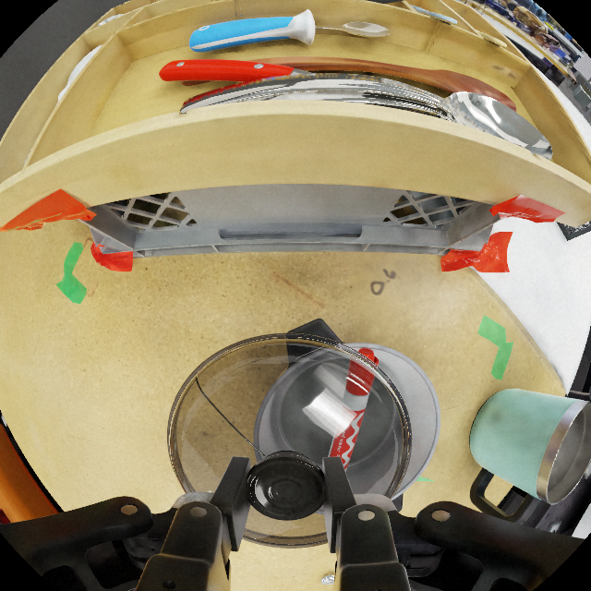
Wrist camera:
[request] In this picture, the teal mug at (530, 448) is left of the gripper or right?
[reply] Right!
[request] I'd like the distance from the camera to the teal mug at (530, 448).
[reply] 0.114 m or so.
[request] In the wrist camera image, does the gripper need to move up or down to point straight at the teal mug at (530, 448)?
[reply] Go down.
